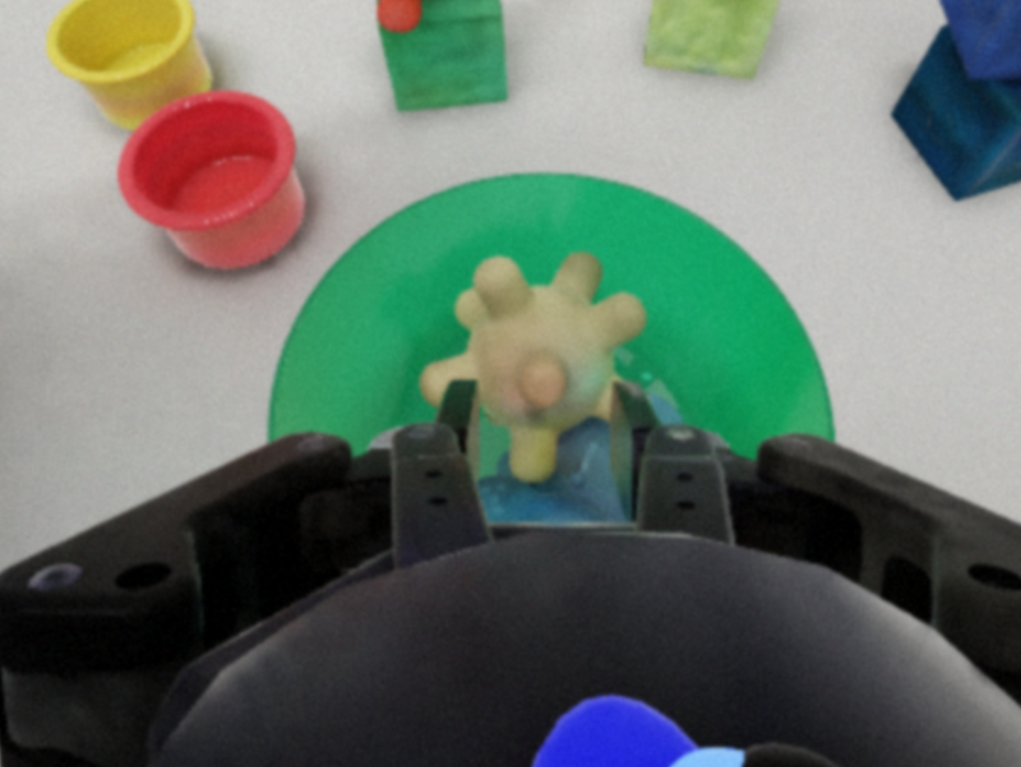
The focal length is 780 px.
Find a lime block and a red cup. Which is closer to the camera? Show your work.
Lime block: pixel (694, 23), depth ~ 35.5 cm
Red cup: pixel (238, 216), depth ~ 29.2 cm
Comparison: 29.2 < 35.5
Closer: red cup
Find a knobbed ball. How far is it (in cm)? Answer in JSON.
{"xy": [559, 376], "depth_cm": 21.8}
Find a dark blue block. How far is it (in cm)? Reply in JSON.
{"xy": [978, 155], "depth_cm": 32.0}
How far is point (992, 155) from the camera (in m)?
0.31
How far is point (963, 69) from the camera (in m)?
0.32
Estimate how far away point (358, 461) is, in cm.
14.0
